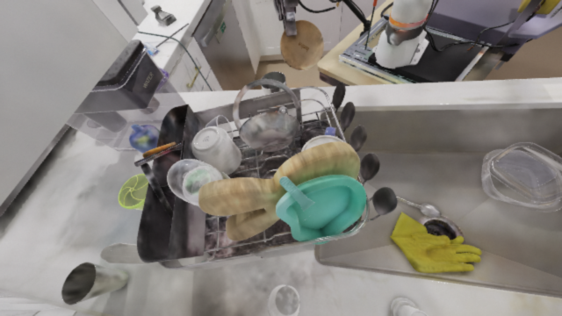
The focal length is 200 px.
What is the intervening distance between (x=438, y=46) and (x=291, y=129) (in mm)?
824

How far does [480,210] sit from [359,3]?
1.695m

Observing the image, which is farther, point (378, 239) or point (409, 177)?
point (409, 177)

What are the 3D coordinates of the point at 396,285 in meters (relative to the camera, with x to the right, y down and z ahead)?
(0.205, 0.227, 0.350)

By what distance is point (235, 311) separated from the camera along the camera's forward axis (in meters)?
0.371

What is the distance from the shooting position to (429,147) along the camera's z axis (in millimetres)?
668

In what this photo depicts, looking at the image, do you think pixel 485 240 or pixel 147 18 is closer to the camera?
pixel 485 240

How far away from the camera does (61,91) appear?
119 mm

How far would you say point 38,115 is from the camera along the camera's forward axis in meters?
0.110

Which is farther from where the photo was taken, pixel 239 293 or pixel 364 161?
pixel 239 293

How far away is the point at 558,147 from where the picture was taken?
23.16 inches

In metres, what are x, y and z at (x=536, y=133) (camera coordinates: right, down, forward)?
(0.721, -0.068, 0.558)

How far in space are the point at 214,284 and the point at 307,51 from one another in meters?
0.528

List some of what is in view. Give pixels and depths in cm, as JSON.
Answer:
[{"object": "metal pan", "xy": [270, 130], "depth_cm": 38.0}, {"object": "rack", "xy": [154, 243], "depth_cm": 32.4}, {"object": "white mug", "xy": [215, 154], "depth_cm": 37.9}, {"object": "round coaster", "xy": [300, 56], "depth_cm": 43.4}, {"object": "teal dish", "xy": [343, 204], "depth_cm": 32.8}]

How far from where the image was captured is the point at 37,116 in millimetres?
109

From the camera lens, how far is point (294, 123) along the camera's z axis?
0.402 metres

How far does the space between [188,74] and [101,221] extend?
75.3 centimetres

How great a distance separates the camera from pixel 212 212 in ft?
0.905
